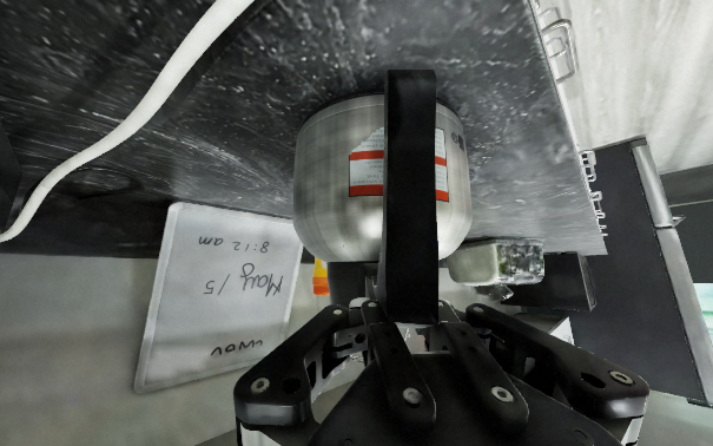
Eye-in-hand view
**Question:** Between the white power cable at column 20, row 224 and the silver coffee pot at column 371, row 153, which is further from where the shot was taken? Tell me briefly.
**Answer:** Looks like the white power cable.

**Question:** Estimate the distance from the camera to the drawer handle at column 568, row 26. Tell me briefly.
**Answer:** Roughly 0.25m.

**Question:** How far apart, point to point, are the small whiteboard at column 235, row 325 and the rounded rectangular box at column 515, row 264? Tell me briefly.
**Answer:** About 0.91m, straight-line.

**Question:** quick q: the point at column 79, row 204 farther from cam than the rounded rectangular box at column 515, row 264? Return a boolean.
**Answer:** False

